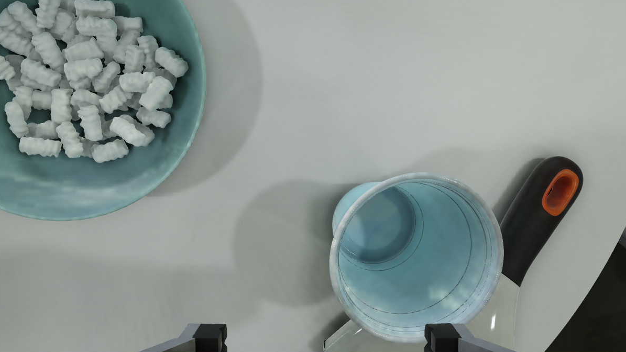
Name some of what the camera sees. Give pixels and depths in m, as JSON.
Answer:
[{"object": "blue cup", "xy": [385, 256], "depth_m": 0.378}]

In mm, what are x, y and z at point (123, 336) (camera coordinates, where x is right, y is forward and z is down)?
(-143, 369, 121)

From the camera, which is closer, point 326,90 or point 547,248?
point 326,90

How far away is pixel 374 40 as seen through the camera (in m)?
0.37

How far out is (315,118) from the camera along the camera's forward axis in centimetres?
36.7

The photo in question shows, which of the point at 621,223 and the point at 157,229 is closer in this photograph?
the point at 157,229

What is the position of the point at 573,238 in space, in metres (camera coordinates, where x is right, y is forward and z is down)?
(0.210, 0.393, 0.050)

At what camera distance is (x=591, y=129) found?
38.6 centimetres

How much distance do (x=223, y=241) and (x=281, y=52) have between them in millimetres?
148

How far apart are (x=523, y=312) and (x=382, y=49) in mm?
238

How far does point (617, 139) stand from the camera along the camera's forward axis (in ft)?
1.28

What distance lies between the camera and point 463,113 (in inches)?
14.83

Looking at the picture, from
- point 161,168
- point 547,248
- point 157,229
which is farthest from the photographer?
point 547,248

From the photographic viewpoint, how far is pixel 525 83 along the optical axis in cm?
37.9

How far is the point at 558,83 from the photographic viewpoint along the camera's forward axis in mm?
381

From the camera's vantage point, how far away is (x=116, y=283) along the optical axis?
365 mm

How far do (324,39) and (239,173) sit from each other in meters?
0.12

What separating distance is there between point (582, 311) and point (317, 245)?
1.10 m
